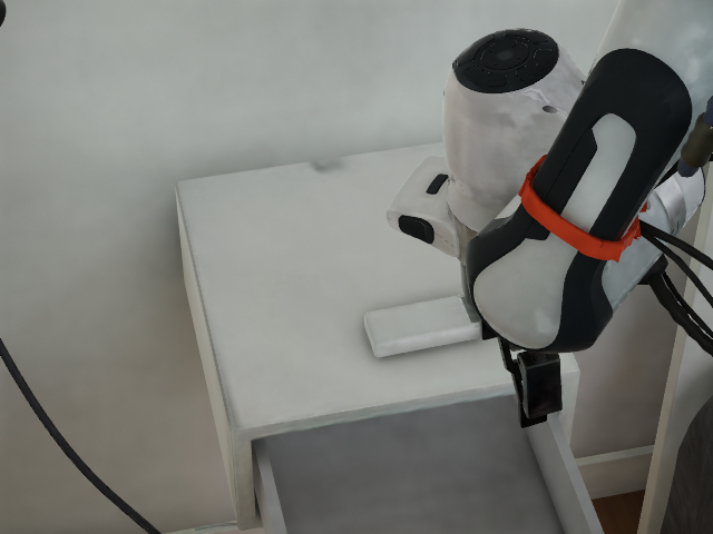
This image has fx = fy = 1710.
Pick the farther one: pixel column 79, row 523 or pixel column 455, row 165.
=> Looks like pixel column 79, row 523.
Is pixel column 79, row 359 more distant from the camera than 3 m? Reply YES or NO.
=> NO
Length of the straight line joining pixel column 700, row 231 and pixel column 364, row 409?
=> ~0.41 m
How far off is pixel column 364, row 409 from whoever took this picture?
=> Pixel column 364, row 409 sits about 1.45 m away.
